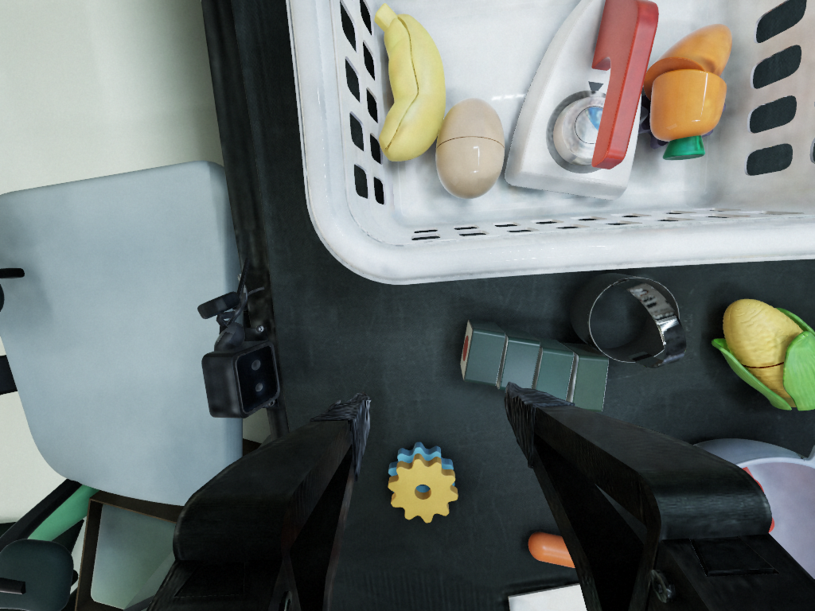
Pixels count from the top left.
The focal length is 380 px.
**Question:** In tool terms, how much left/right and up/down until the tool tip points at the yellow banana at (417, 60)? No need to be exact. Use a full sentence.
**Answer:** Lining up the fingers on the yellow banana at (417, 60) means moving them 0 centimetres to the left and 14 centimetres up.

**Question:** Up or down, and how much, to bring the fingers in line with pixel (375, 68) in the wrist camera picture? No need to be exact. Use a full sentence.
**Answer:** In the wrist camera image, the vertical offset of pixel (375, 68) from the gripper's pointing line is 14 centimetres up.

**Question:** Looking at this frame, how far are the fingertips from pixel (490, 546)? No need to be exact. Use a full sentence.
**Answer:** Pixel (490, 546) is located 24 centimetres from the end effector's fingertips.

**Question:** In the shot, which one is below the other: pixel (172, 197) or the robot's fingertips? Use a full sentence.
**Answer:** In the shot, the robot's fingertips are below pixel (172, 197).

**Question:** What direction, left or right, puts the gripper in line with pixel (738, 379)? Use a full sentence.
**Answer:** To center on pixel (738, 379), the arm must translate right.

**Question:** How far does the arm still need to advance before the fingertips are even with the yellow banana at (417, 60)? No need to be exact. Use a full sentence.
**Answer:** The forward distance from the fingertips along the gripper's axis to the yellow banana at (417, 60) is 14 centimetres.

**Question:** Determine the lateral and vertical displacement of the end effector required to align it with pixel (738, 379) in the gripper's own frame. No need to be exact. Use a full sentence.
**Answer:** The sideways and vertical offset from the gripper's axis to pixel (738, 379) is 24 centimetres to the right and 7 centimetres down.

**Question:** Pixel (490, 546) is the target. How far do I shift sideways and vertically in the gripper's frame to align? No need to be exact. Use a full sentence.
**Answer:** To center pixel (490, 546) on the tool axis, the gripper moves 6 centimetres to the right and 22 centimetres down.

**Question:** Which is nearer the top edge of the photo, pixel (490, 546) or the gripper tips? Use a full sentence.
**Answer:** The gripper tips are closer to the top edge than pixel (490, 546).

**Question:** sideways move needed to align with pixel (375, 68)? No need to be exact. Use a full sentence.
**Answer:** The side-to-side move that centers the gripper on pixel (375, 68) is 3 centimetres to the left.

